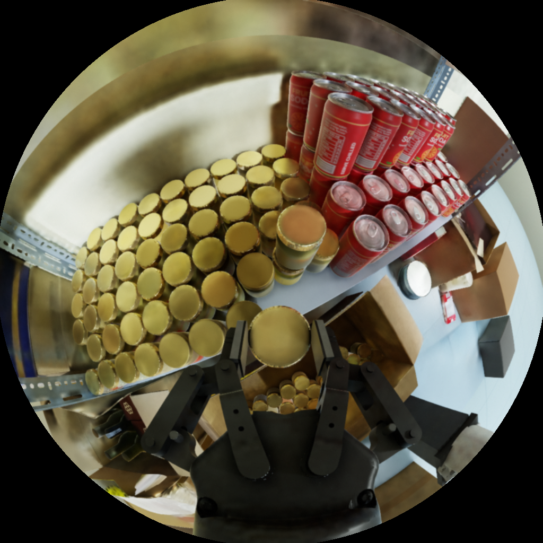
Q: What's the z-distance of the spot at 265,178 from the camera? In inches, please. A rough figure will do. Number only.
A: 12
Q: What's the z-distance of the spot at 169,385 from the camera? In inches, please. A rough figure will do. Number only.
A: 17
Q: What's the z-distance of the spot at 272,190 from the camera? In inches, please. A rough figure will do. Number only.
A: 11
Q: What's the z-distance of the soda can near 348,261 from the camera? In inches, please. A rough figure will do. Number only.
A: 10
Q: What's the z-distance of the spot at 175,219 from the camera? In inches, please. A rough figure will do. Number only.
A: 11
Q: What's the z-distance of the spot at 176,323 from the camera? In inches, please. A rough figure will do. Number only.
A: 10
